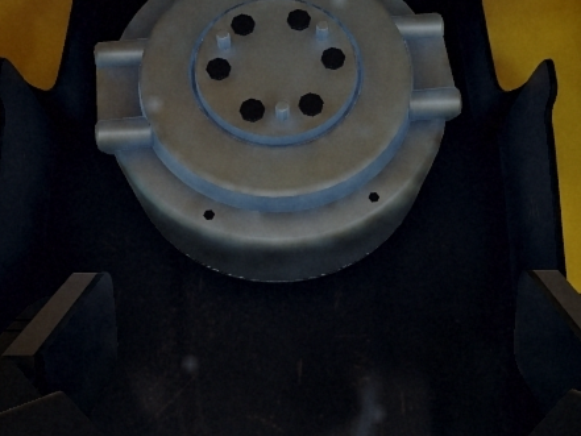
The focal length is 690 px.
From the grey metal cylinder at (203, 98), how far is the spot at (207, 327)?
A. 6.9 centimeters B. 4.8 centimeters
A
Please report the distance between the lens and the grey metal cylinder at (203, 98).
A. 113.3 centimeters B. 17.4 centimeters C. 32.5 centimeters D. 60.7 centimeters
B
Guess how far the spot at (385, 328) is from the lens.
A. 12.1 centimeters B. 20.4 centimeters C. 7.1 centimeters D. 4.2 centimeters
B
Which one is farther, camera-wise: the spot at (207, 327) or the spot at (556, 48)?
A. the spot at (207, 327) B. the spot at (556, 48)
B
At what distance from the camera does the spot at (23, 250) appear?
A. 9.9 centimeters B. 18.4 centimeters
B
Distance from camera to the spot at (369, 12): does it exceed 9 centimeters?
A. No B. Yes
B
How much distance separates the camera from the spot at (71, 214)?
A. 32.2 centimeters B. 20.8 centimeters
B
